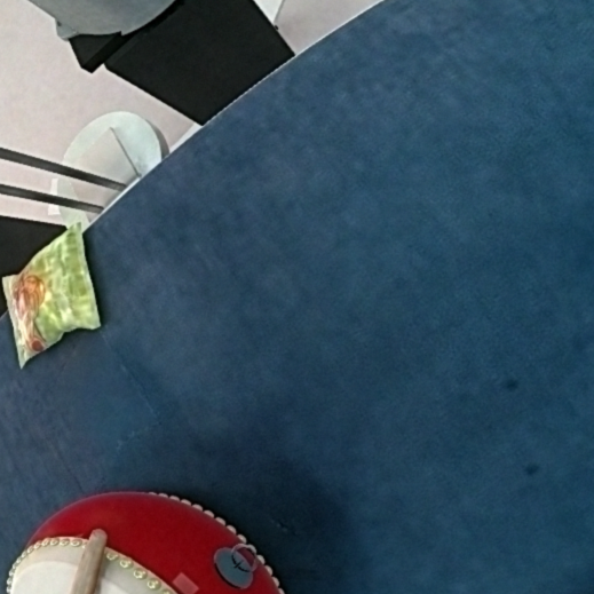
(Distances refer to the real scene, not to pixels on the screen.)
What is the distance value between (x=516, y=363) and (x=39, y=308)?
0.374m

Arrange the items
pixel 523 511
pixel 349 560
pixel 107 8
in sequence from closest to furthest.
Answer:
1. pixel 523 511
2. pixel 349 560
3. pixel 107 8

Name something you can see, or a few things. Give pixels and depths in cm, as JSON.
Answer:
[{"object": "green snack bag", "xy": [45, 297], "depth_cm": 39.6}]

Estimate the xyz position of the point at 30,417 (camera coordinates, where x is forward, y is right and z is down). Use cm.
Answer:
(44.0, -26.0, 10.9)

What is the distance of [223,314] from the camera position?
0.372 m

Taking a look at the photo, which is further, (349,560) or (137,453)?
(137,453)

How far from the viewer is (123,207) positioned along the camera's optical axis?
0.404 m

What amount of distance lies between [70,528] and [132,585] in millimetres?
68

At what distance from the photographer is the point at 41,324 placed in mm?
402

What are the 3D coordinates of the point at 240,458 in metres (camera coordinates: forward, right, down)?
(0.366, -0.043, 0.120)

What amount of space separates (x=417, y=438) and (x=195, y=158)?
26.4cm

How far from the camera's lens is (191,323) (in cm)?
38.1

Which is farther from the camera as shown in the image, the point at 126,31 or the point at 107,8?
the point at 126,31

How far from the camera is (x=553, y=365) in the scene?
0.978ft

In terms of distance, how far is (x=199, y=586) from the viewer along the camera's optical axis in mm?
272

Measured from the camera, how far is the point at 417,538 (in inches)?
12.70

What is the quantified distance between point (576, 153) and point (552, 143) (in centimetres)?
1.7

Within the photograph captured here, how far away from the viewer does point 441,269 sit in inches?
12.74
